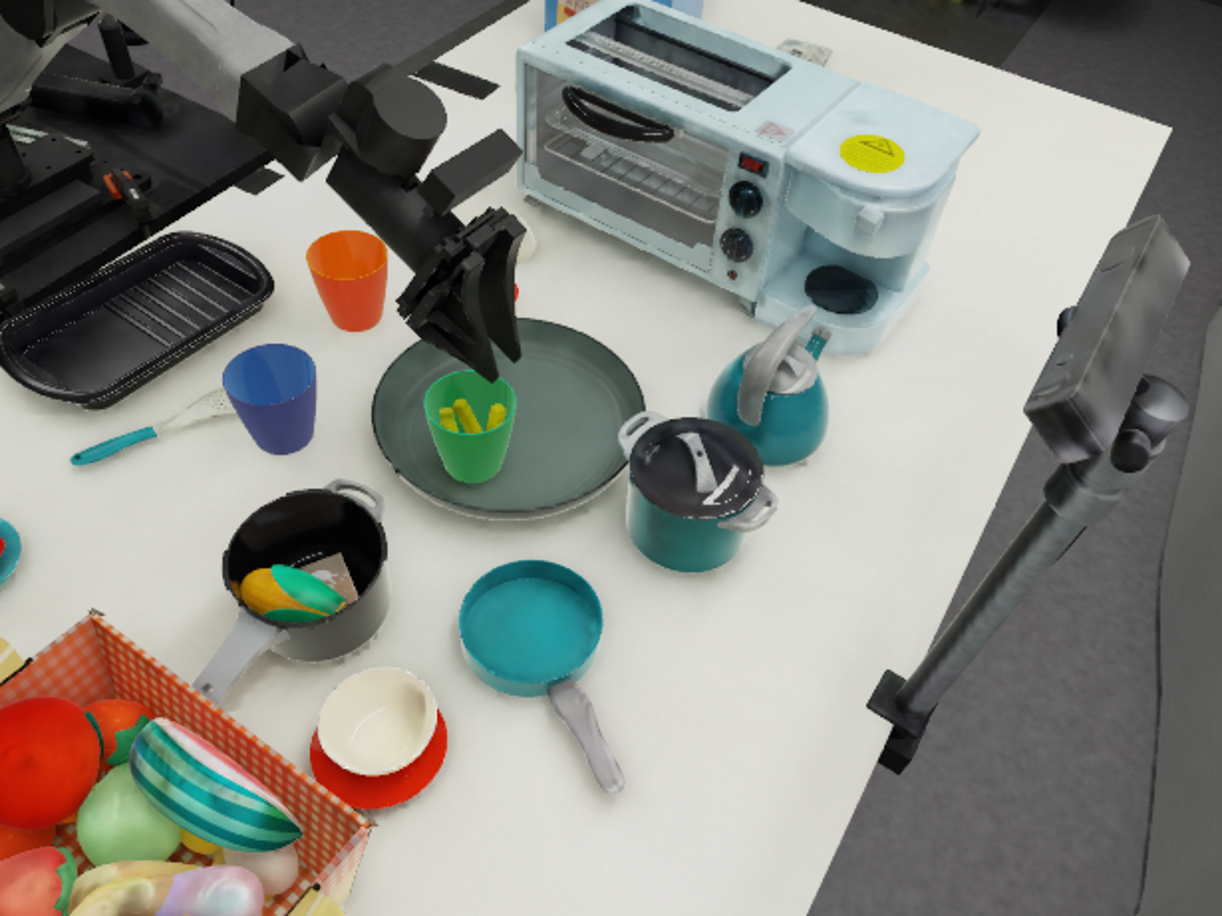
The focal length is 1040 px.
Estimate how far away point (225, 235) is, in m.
1.142
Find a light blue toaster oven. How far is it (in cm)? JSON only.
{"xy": [867, 161], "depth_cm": 96.6}
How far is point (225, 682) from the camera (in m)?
0.719
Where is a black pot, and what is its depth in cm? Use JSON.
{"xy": [291, 527], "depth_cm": 82.9}
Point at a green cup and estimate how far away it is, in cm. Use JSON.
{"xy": [483, 450], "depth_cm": 88.7}
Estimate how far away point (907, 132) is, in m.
1.008
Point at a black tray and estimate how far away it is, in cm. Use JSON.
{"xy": [104, 360], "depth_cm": 100.0}
